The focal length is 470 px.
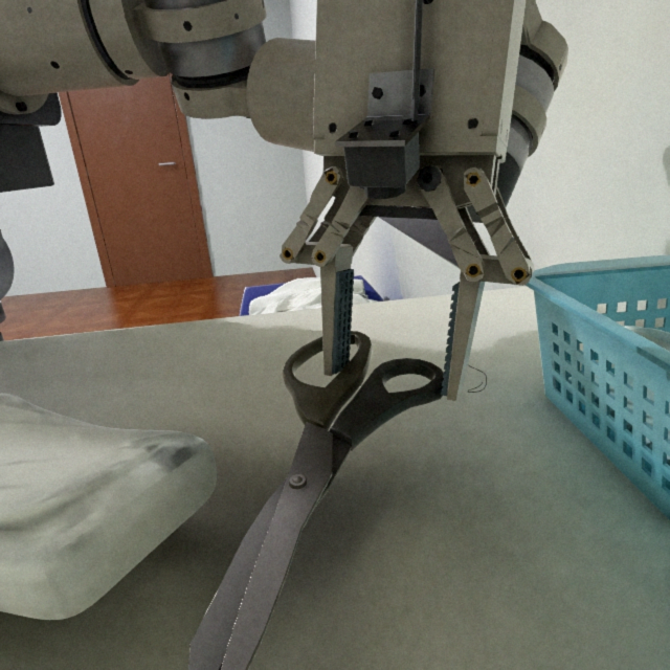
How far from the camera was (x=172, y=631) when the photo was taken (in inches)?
7.40

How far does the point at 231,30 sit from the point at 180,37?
4.8cm

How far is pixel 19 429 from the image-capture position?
0.205 meters

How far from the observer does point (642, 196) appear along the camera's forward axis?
16.29 inches

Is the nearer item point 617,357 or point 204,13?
point 617,357

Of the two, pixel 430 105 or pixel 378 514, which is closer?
pixel 430 105

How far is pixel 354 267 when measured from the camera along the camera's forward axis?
2025mm

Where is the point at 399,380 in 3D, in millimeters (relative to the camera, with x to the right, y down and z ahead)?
(51, 36, 375)

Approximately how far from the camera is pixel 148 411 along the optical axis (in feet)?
1.164

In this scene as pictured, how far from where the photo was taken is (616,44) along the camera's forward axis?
424 mm

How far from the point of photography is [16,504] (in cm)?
15.9

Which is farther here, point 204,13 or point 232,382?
point 204,13

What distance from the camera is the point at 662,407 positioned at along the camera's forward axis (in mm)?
209

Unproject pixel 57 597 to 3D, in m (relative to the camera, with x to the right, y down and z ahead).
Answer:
(-0.091, 0.086, 0.153)

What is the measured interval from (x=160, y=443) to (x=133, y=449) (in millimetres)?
12

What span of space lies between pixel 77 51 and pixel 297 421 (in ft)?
1.367

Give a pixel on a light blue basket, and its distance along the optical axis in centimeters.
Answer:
(556, 295), 27.5 centimeters

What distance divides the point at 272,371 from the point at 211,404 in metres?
0.066
